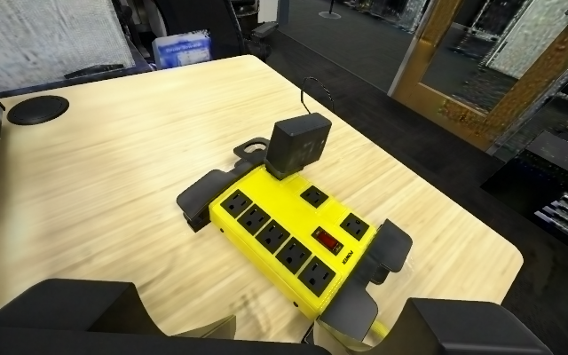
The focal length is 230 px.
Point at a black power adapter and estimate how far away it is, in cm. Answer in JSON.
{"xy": [305, 142], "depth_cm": 26.6}
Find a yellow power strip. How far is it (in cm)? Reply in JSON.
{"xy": [265, 203], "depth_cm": 26.3}
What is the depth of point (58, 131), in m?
0.364
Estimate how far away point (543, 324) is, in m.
1.041
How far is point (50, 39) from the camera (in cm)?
52.9
